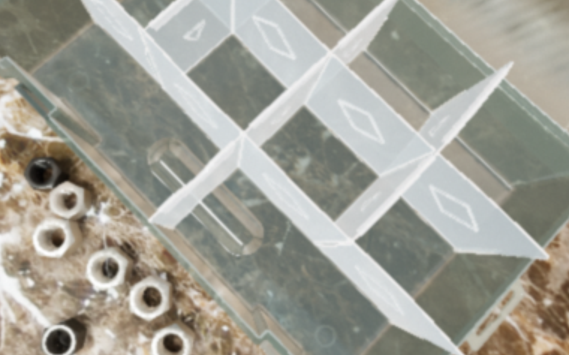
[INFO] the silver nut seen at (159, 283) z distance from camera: 6.0 in
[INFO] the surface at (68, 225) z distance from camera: 5.9 in
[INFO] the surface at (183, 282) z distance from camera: 6.6 in
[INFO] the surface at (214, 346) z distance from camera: 6.4 in
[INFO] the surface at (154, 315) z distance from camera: 5.8 in
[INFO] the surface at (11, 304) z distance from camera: 5.5 in
